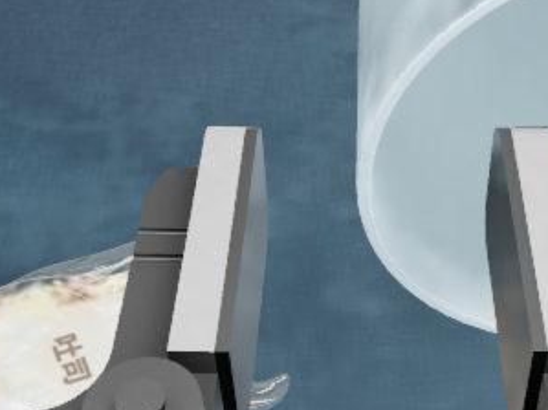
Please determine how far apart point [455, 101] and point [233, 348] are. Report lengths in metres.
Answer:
roughly 0.092 metres
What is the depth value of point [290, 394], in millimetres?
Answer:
roughly 453 millimetres
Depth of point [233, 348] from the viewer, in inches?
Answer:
roughly 4.9 inches
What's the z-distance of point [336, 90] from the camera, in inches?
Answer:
roughly 22.9 inches
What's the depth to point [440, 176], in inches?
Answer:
roughly 7.3 inches
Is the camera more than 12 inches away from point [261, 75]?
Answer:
yes
